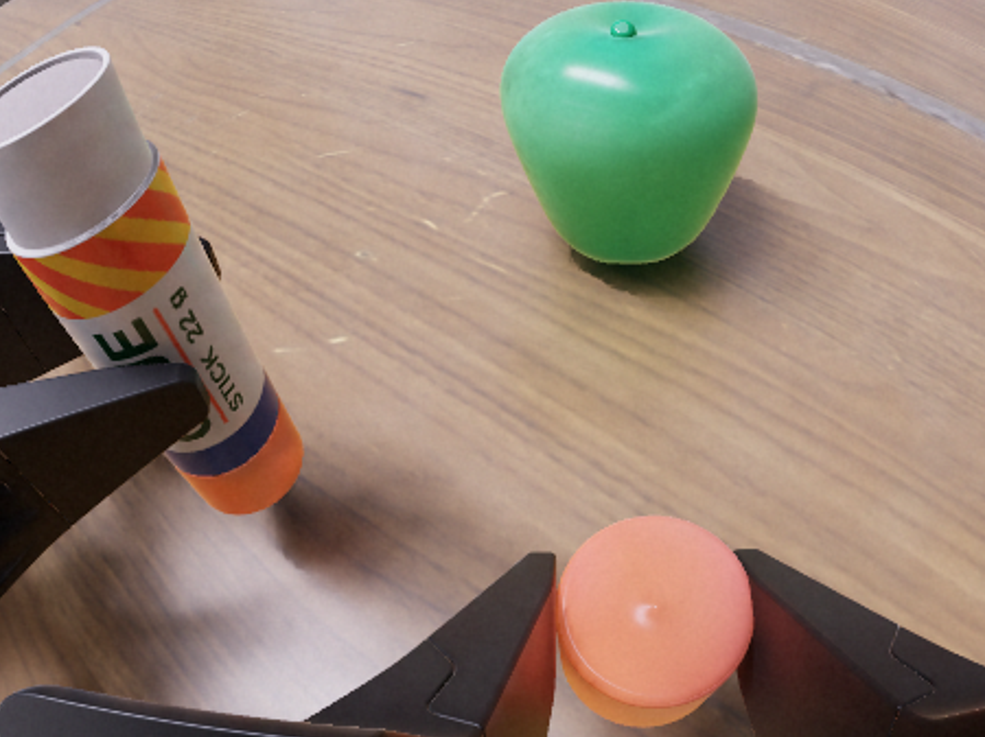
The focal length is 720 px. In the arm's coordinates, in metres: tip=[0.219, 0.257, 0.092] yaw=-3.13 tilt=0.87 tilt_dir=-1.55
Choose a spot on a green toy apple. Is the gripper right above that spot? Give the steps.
Green toy apple: pixel (600, 112)
Where the gripper would land: (615, 661)
Gap right in the picture ≈ -0.001 m
Gap up in the picture ≈ 0.107 m
Picture right, in the arm's axes = (cos(yaw), sin(yaw)) = (cos(-3.13), sin(-3.13)) = (-1.000, -0.012)
Picture up, in the arm's axes = (-sin(yaw), cos(yaw)) = (0.012, -1.000)
Move = gap right * picture right + gap up * picture up = -0.001 * (-1.000, -0.012) + 0.107 * (0.012, -1.000) = (0.002, -0.107) m
Goal = tip + move = (0.219, 0.257) + (0.002, -0.107) = (0.221, 0.150) m
Length of the move = sqrt(0.002^2 + (-0.107)^2) = 0.107 m
Lined up (within 0.02 m)? 0.107 >= 0.02, so no
